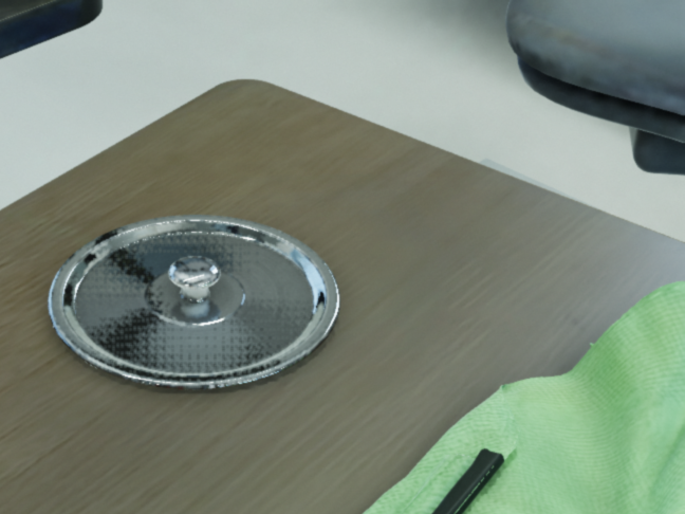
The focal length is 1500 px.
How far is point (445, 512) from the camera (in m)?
0.408
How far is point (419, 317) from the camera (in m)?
0.503
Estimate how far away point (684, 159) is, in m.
1.150
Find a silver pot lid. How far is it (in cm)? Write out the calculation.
Pixel: (234, 310)
Edges: (47, 302), (340, 302)
Size in pixels = 340 − 47 = 293 px
True size ≈ 9.8 cm
Distance = focal length × true size ÷ size in pixels = 1500 × 9.8 ÷ 293 = 50.2 cm
